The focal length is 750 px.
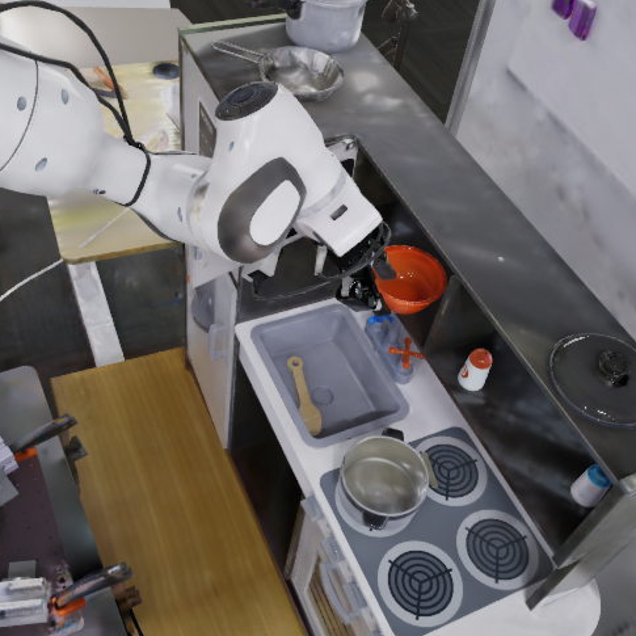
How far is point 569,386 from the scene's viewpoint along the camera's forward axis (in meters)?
0.788

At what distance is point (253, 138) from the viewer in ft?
2.394

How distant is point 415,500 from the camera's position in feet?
3.621

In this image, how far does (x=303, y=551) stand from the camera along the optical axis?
4.332ft

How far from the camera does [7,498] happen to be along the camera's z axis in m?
1.091

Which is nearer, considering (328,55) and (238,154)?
(238,154)

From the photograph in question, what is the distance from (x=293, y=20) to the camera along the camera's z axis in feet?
3.735

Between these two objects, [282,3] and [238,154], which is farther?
[282,3]

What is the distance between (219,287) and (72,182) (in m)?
0.706

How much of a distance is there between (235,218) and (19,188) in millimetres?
206

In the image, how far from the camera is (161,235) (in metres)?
0.835

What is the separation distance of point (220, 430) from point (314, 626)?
436 mm

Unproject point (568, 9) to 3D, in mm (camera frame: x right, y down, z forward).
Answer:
(381, -469, 1151)

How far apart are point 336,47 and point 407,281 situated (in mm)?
384

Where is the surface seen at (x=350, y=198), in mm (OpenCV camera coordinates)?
(35, -128, 810)

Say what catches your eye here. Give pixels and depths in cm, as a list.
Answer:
- door (217, 300): 135.3 cm
- black pot lid (624, 397): 78.3 cm
- cooking pot (371, 468): 113.0 cm
- sink basin (335, 344): 136.8 cm
- silver metal frying pan (316, 80): 112.2 cm

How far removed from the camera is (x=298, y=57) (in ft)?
3.716

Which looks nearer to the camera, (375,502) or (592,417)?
(592,417)
